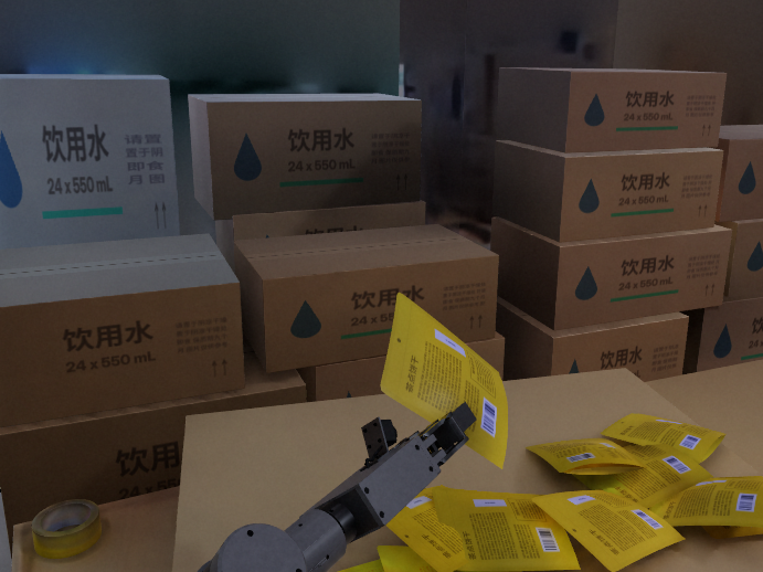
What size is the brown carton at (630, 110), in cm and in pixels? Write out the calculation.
True size ≈ 59.7 cm
Endpoints: (497, 109), (722, 112)
Apparent size = √((722 - 497)² + (112 - 109)²) = 225 px
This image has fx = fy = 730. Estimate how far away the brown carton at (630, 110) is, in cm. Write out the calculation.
Distance = focal length × true size / apparent size = 730 × 59.7 / 225 = 193.7 cm
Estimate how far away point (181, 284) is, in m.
1.472
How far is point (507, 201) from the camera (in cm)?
204.9
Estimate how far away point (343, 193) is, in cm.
218.8
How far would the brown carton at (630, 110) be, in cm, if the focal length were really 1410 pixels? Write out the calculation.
Distance = focal length × true size / apparent size = 1410 × 59.7 / 225 = 374.1 cm
